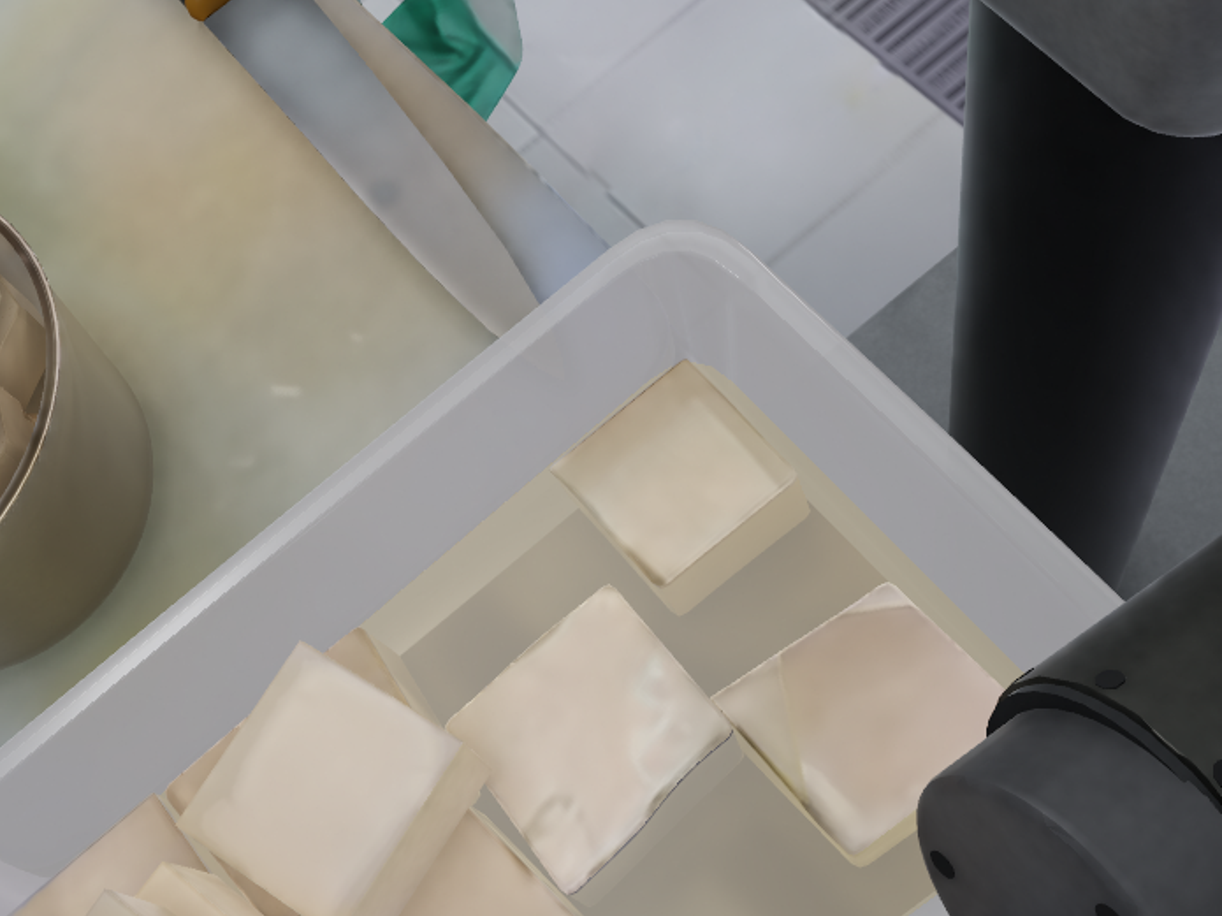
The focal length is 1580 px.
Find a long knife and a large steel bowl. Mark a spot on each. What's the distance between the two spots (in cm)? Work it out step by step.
Long knife: pixel (250, 25), depth ~ 69.4 cm
Large steel bowl: pixel (85, 454), depth ~ 56.9 cm
Difference in the image plane ~ 20.2 cm
Depth difference = 69.4 - 56.9 = 12.5 cm
Total distance = sqrt(difference in the image plane**2 + depth difference**2) = sqrt(20.2**2 + 12.5**2) = 23.8 cm
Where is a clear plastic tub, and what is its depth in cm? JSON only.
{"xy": [720, 892], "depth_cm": 52.1}
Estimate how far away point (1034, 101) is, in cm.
57.7
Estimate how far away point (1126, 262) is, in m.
0.649
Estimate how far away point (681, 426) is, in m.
0.572
